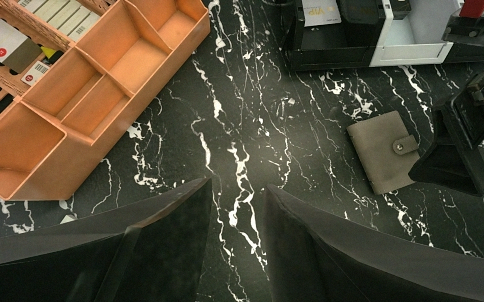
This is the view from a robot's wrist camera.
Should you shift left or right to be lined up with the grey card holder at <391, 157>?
Right

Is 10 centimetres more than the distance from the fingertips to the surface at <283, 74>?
No

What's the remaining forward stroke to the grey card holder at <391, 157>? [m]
0.175 metres

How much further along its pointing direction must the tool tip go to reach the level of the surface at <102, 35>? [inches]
9.6 inches

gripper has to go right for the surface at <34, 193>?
No

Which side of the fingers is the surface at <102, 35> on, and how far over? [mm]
Left by 168 millimetres

